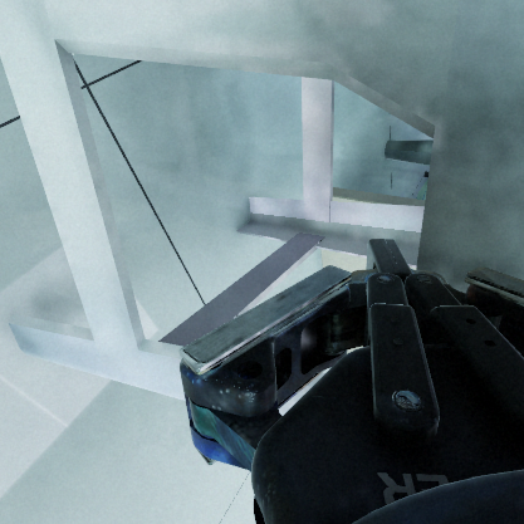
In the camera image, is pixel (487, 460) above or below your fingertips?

Below.

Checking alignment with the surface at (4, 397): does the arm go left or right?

left

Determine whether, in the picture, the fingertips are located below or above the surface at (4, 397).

Above.

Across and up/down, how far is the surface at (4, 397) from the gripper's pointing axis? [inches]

left by 12.9, down by 8.2

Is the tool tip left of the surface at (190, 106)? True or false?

False.

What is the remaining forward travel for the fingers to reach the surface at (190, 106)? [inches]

13.8

